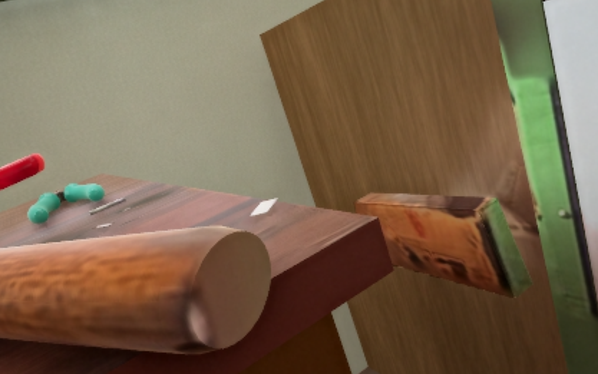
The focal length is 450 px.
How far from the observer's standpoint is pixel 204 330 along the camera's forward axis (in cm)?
9.0

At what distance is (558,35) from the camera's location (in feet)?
1.445

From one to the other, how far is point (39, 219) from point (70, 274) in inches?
11.54

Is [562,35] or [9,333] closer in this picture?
[9,333]

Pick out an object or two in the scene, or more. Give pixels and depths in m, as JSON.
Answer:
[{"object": "teal handled pliers", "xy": [62, 195], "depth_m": 0.454}, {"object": "hammer", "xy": [141, 294], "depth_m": 0.093}, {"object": "red handled paint brush", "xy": [17, 172], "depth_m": 0.255}]

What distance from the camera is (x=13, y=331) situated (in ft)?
0.388

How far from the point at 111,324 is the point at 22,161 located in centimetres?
20.6

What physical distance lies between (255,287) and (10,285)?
0.069 metres

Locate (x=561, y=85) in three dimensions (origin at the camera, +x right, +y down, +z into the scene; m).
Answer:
(0.256, -0.100, 0.456)

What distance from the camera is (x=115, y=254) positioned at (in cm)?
10.6

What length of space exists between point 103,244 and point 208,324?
0.041 meters

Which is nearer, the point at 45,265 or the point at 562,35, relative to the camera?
the point at 45,265

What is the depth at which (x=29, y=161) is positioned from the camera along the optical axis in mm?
257

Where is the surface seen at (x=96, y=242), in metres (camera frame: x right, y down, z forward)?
(-0.054, 0.015, 0.118)

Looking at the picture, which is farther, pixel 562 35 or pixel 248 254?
pixel 562 35

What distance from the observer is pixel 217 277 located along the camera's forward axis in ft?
0.314

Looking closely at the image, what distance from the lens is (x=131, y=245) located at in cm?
10.7

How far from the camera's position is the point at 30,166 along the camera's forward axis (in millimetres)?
257
